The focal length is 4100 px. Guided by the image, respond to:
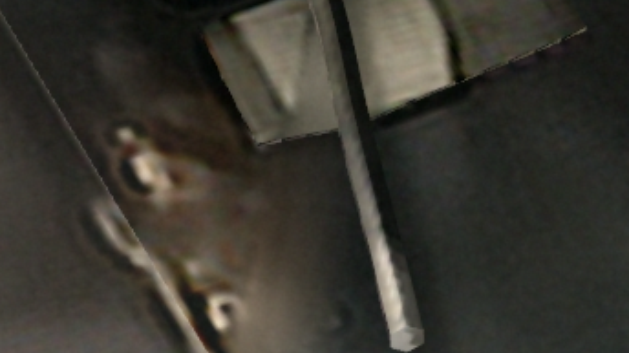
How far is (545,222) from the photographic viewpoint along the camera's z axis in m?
0.57

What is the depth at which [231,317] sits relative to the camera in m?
0.56

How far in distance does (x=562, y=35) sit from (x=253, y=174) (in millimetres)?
52

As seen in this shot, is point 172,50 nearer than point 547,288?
No

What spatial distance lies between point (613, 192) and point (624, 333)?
2.7cm

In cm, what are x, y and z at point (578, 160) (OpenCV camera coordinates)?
(3.7, -0.2, 58.1)

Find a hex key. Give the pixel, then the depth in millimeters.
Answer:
(401, 299), 553 millimeters

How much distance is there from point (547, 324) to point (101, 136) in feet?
0.24

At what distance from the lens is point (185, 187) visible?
580mm

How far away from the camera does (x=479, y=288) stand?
0.56 meters

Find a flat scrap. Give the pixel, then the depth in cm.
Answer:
(459, 11), 60.2 cm

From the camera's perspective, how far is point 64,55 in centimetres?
60.0

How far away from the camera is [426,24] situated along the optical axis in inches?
23.62

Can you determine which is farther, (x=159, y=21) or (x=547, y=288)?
(x=159, y=21)

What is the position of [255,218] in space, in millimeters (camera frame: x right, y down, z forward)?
(-8, 6, 575)

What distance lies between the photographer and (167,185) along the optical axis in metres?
0.58

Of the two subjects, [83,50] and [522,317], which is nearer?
[522,317]

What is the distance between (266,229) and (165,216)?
14mm

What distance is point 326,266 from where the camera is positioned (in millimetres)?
568
